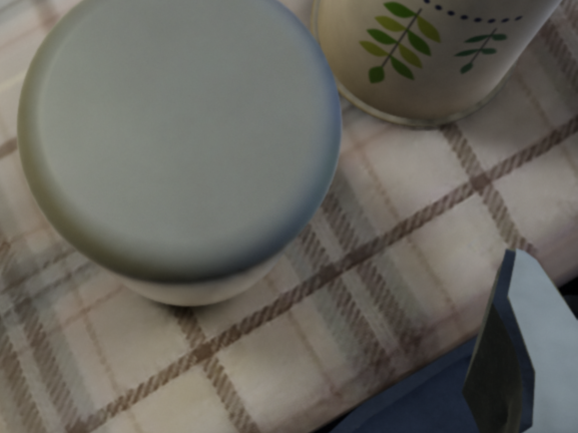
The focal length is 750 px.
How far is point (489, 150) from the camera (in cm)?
25.3
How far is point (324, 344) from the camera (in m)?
0.241
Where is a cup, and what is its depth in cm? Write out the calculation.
Location: (209, 91)
Edges: (50, 30), (308, 223)
Span in the image = √((308 − 50)² + (223 − 30)²) = 322 px
Physical span ≈ 6.7 cm
Depth = focal length × physical span ÷ span in the image = 750 × 6.7 ÷ 322 = 15.6 cm
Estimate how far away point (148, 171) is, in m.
0.149
